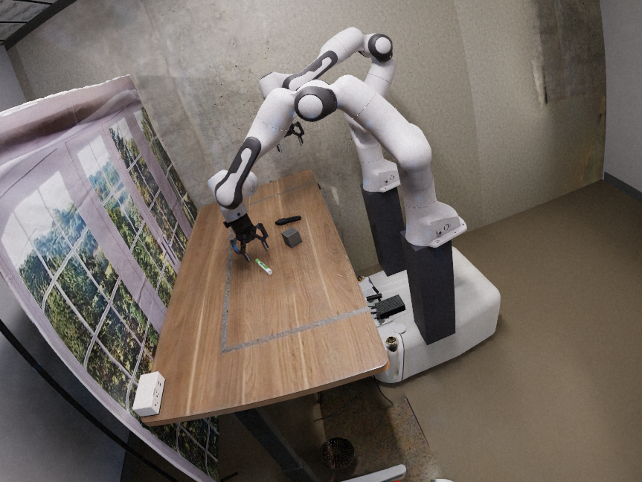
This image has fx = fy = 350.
Is it the case that the surface at (65, 30) is closer to the camera than the white box located at (152, 406)? No.
Calculate the distance from the surface at (452, 288) to the white box located at (152, 406). Give it in metres. Leave out the unit. 1.11
Work out whether the surface at (132, 65) or the surface at (549, 254) is the more distant one. surface at (549, 254)
How far does the camera sit from the surface at (488, 202)? Give it in metres. Leave out the unit. 2.42
